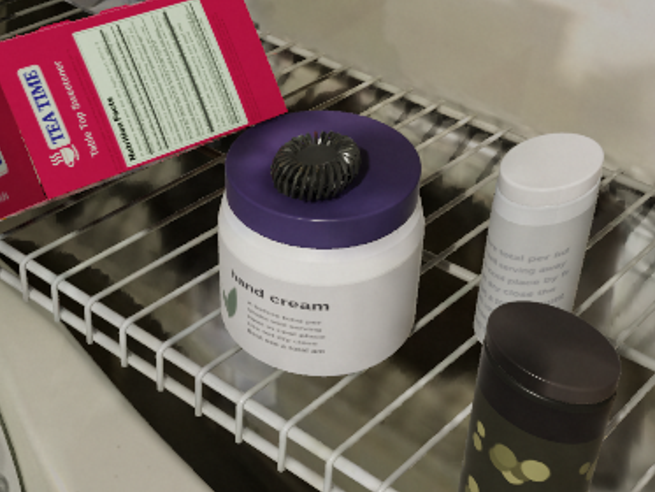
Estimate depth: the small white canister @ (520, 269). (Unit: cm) 45.2 centimetres
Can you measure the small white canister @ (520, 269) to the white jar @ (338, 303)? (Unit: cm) 8.0 centimetres
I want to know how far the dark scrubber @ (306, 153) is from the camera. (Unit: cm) 43.1 centimetres
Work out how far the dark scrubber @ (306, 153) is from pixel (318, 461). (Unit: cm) 62.7 centimetres
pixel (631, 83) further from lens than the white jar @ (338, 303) yes
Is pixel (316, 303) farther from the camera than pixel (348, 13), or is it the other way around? pixel (348, 13)
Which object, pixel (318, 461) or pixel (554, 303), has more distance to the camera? pixel (318, 461)
